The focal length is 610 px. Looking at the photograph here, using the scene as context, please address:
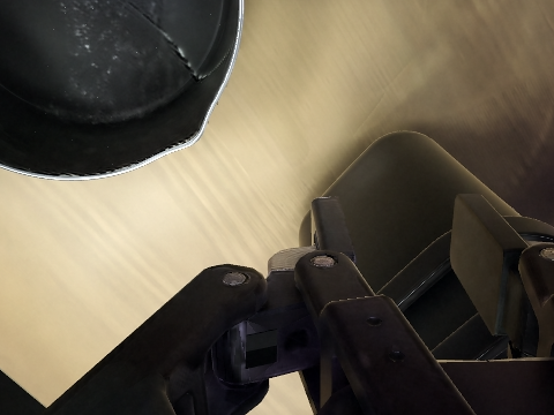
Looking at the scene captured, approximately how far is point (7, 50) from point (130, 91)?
7.0 cm

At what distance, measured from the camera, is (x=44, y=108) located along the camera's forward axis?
0.35m

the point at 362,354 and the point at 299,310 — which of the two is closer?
the point at 362,354

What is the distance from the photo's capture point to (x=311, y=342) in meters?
0.12

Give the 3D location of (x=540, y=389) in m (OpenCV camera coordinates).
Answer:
(0.038, 0.026, 0.089)

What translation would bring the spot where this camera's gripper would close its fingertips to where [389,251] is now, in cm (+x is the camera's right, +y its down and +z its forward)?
(1.7, 1.4, 10.0)

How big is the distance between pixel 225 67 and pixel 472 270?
16.9 centimetres

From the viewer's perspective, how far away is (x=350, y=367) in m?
0.09

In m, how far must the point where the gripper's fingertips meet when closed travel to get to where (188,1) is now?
0.21

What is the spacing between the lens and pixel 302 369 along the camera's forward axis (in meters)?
0.12

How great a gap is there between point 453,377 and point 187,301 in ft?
0.15

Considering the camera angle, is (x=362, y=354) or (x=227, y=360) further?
(x=227, y=360)

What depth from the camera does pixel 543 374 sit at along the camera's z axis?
0.09 meters

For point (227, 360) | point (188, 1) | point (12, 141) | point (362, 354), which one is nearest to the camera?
point (362, 354)

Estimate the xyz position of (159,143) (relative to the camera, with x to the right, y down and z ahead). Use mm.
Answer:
(-58, -32, 300)

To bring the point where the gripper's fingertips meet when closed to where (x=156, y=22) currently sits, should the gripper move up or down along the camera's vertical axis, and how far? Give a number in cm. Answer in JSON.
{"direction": "up", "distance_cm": 10.8}

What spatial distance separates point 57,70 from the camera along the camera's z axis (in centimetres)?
33.9

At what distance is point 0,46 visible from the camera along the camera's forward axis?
12.98 inches

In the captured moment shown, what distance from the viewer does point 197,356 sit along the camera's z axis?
100mm

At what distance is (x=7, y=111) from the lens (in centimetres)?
32.7

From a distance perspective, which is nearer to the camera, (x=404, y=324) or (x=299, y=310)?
(x=404, y=324)

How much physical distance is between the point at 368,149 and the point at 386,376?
0.937ft

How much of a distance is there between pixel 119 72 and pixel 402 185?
0.559ft

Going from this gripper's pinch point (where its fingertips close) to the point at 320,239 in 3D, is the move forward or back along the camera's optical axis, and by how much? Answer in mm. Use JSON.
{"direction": "back", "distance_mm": 29}

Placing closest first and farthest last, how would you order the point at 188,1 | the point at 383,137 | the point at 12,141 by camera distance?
the point at 12,141
the point at 188,1
the point at 383,137

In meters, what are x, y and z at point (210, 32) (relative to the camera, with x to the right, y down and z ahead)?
(-0.037, -0.098, 0.338)

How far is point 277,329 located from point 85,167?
20.8 centimetres
